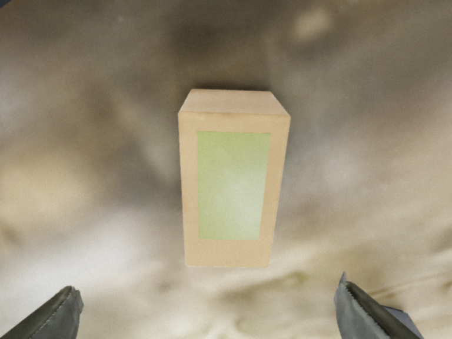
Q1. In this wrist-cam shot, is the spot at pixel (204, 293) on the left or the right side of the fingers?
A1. Left

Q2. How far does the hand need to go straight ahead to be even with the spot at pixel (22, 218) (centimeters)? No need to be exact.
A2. ~14 cm

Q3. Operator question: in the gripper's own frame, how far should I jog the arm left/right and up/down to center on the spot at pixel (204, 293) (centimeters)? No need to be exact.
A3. Left 2 cm, down 18 cm

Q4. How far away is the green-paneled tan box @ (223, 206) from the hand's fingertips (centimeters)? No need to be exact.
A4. ~7 cm

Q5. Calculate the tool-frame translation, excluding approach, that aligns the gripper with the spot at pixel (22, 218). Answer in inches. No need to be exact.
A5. Left 7 in, down 3 in

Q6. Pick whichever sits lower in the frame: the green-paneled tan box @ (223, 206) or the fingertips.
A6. The fingertips

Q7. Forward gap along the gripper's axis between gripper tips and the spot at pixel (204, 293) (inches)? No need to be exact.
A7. ~5 in

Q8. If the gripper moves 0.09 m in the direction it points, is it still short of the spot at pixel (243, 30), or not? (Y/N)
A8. Y

